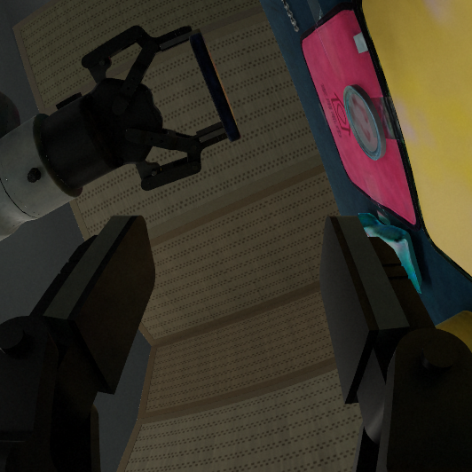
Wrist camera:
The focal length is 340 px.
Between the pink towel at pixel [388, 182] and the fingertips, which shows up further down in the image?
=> the fingertips
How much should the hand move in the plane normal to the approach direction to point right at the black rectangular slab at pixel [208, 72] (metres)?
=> 0.029 to the left / 0.027 up
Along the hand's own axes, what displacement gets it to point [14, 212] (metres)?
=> 0.214 to the left / 0.072 down / 0.152 forward
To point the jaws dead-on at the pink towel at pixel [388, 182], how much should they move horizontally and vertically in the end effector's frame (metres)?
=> 0.176 to the right / 0.130 down
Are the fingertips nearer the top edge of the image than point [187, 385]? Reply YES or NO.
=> YES
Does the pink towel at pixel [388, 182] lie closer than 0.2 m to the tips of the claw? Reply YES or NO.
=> NO
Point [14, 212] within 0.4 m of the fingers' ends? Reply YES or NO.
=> YES
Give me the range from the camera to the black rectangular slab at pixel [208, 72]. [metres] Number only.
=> 0.210
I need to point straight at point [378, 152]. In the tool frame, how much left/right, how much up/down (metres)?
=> 0.151 to the right / 0.083 down
